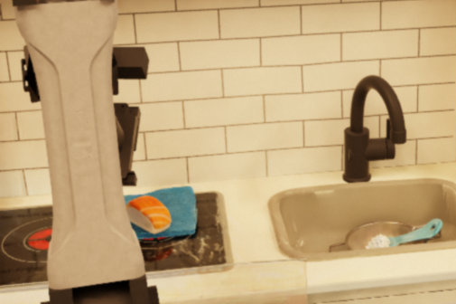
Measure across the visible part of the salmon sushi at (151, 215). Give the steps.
Real size ≈ 5.4 cm
Edge pixels: (129, 202), (169, 225)
Size in pixels = √((169 - 129)² + (225 - 202)²) = 46 px
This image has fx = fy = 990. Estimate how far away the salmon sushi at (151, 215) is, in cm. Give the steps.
Depth = focal length · real size / size in pixels = 990 · 5.4 / 46 = 116.2 cm
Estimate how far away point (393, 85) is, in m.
1.253
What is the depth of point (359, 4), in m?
1.205
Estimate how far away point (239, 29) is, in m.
1.189
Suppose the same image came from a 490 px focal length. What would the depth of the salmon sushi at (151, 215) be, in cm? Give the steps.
Depth = focal length · real size / size in pixels = 490 · 5.4 / 46 = 57.5 cm
